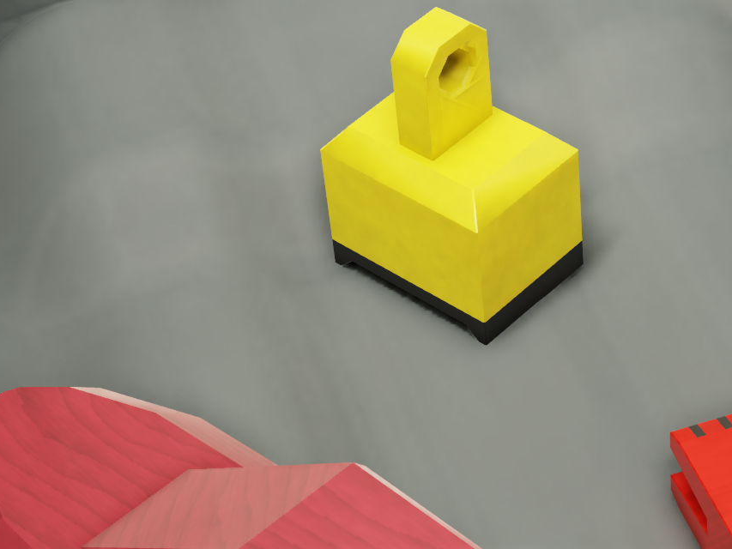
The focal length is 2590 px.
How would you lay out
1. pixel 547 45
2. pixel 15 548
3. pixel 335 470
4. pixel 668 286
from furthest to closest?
1. pixel 547 45
2. pixel 668 286
3. pixel 15 548
4. pixel 335 470

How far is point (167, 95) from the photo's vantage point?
606mm

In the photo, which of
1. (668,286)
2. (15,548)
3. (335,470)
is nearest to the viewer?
(335,470)

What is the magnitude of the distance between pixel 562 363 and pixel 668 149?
6.7 cm

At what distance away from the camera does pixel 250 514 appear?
0.46 m

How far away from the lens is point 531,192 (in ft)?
1.83

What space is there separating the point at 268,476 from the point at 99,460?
0.177ft

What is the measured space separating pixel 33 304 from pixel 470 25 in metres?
0.12

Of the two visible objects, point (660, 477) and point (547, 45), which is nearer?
point (660, 477)

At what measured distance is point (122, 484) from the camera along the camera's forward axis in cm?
51.2

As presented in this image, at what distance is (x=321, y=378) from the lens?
56.6cm

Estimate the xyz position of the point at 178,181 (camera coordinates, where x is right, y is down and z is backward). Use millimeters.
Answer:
(-43, -21, -591)

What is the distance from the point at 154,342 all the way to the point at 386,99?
0.243 feet

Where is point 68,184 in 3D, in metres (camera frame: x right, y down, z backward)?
(-0.068, -0.021, -0.593)

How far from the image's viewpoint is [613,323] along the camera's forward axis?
0.57 metres

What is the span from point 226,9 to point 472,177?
117 mm

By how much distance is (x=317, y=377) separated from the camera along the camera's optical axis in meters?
0.57

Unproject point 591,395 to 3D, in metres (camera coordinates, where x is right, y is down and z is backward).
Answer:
(0.048, 0.026, -0.556)

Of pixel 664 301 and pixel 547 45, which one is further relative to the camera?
pixel 547 45

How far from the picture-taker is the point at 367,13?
2.079 ft

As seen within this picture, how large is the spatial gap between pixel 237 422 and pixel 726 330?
0.11 meters

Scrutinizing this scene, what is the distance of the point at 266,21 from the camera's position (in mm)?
636

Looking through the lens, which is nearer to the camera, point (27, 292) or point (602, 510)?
point (602, 510)
